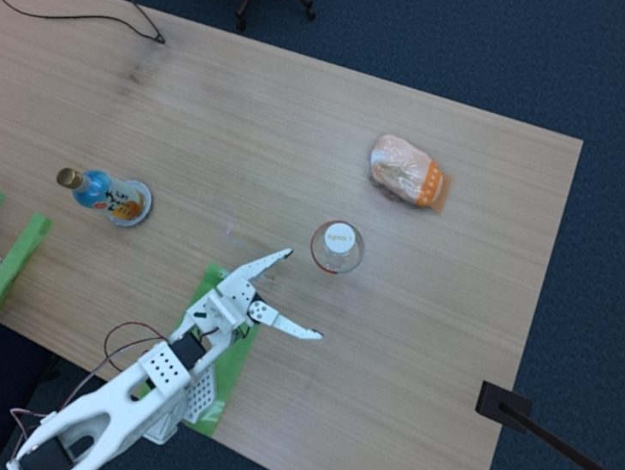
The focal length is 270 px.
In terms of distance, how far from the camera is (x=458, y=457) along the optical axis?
414 millimetres

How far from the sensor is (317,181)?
51.0 centimetres

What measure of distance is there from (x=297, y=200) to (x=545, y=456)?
52.80 inches

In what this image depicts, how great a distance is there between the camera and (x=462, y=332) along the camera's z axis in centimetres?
44.7

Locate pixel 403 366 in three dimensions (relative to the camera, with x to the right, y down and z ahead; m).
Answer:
(0.149, 0.216, 0.442)

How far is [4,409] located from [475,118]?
1.347 meters

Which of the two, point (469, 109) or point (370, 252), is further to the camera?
point (469, 109)

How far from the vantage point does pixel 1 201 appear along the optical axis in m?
0.542

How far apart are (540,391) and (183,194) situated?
1410 mm

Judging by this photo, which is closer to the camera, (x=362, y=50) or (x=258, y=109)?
(x=258, y=109)

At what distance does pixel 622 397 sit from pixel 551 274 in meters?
0.491

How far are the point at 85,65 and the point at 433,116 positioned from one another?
754 millimetres

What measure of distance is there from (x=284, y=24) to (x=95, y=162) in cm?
133.4

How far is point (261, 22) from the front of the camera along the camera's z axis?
143.6cm

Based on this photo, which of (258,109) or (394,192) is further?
(258,109)

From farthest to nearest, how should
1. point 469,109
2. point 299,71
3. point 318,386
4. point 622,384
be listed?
point 622,384, point 299,71, point 469,109, point 318,386

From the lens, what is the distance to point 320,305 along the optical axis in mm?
468

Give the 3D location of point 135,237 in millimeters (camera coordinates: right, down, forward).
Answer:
(-340, 5, 511)

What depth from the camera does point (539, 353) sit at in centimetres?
106.5

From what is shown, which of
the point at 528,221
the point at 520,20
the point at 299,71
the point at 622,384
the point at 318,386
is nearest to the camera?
the point at 318,386

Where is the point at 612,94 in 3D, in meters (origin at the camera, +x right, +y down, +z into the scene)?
(1.357, -0.634, 1.246)

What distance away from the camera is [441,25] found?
1.367 m

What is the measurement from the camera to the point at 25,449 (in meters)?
0.218
